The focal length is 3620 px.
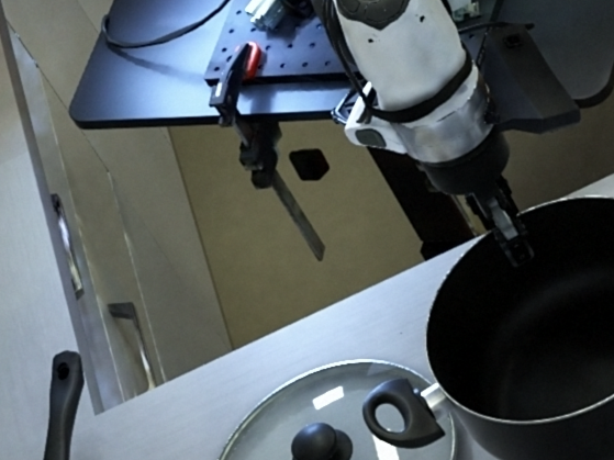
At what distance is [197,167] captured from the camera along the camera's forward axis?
509.3cm

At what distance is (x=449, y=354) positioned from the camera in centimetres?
317.5

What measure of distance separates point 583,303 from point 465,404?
147 millimetres

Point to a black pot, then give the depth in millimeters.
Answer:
[580, 403], 3153 millimeters

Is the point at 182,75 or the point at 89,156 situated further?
the point at 89,156

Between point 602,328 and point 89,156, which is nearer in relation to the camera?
point 602,328

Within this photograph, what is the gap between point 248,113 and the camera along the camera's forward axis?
11.886ft

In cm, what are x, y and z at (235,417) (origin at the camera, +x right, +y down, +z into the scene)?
(-6.8, 17.9, 344.9)

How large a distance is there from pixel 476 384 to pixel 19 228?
716 mm

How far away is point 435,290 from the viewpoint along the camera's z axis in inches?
135.88

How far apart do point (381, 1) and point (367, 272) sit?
1.883 metres

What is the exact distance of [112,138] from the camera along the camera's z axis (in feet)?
14.890

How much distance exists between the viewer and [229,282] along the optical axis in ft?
16.145

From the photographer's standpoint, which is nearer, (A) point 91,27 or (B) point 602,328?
(B) point 602,328

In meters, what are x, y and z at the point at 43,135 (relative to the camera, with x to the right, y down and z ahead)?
(-0.299, -0.107, 4.107)

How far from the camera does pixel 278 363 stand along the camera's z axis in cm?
347.2

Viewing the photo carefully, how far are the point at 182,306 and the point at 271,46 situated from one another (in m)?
0.872

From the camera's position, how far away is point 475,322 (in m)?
3.211
